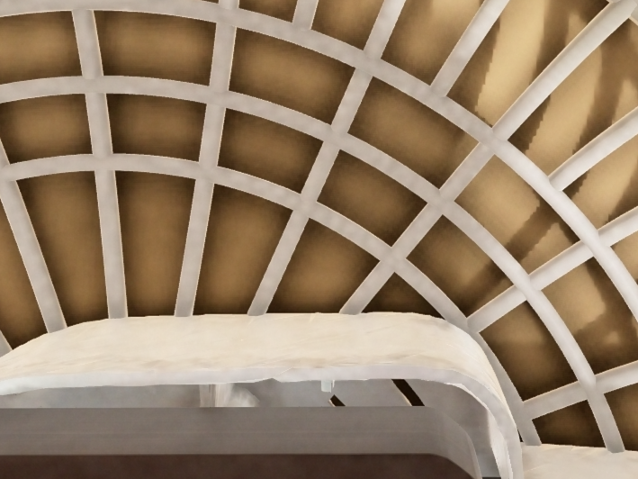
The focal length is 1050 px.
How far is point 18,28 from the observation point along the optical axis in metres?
0.127

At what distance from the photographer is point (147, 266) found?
0.432ft

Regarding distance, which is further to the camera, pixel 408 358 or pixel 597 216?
pixel 597 216

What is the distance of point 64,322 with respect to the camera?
0.133 m

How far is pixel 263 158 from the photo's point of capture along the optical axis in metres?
0.128

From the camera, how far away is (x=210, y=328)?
0.122m

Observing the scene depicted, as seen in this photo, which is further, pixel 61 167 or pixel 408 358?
pixel 61 167

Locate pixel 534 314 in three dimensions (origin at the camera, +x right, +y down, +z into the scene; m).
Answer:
(0.027, 0.009, 0.129)

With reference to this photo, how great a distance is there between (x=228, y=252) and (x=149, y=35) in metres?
0.027

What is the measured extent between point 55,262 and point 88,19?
0.103ft

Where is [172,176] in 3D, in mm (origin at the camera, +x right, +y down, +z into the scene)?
(-18, -8, 129)

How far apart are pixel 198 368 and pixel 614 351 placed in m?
0.055

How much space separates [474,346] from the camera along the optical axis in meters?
0.120

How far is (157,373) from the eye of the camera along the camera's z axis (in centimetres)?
10.3

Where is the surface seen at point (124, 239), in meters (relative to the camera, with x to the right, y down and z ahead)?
(-0.024, 0.000, 0.131)

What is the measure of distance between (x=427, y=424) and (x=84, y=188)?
5.3cm

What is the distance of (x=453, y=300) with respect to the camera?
13.0cm

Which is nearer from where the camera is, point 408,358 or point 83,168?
point 408,358

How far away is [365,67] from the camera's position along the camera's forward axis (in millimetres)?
115
